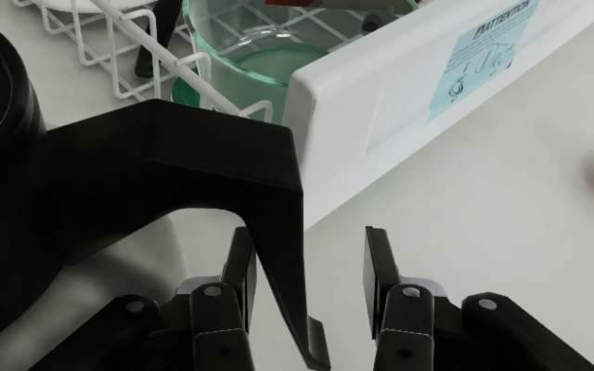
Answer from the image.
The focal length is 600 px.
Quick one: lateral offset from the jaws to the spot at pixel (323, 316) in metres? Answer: 0.01 m to the right.
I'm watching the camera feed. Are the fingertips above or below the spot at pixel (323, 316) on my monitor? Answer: Above.
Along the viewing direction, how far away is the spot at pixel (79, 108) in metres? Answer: 0.40 m.
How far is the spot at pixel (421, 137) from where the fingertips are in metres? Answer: 0.17 m.
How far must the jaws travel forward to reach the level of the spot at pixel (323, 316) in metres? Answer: 0.09 m.
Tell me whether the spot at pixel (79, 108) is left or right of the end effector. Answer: Left.
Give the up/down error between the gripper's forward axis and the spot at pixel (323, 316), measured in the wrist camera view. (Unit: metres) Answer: 0.09 m down.
